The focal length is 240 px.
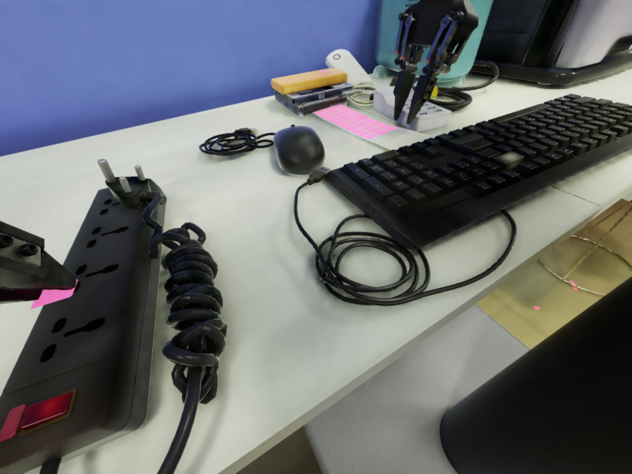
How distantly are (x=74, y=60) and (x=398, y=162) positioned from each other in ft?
1.799

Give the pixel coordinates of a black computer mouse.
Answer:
(305, 158)

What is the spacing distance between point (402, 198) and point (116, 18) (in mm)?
548

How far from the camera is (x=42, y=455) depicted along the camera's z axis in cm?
10.4

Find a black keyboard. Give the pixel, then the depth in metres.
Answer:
[429, 170], 0.248 metres

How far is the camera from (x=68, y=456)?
0.114 metres

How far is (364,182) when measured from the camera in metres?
0.242

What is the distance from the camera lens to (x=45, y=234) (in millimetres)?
253

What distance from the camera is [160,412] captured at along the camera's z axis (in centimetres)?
13.3

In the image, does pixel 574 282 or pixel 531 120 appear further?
pixel 574 282

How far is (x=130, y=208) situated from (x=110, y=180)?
0.028 metres

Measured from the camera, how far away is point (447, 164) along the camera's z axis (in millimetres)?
264

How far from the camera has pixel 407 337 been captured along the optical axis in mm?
153

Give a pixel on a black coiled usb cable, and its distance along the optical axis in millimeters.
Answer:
(247, 137), 368 millimeters

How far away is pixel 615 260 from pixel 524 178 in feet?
4.587

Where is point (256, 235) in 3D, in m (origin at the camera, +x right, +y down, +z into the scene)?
(-0.056, -0.001, 0.231)

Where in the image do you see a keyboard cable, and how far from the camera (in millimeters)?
(352,291), 163 millimeters

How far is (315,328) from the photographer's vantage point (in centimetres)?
16.2

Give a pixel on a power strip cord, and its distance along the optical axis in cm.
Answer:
[197,315], 14.3 cm

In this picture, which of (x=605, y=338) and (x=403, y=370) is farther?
(x=403, y=370)

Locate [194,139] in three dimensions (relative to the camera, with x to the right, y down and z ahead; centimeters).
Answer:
(-20.6, -16.4, 41.1)
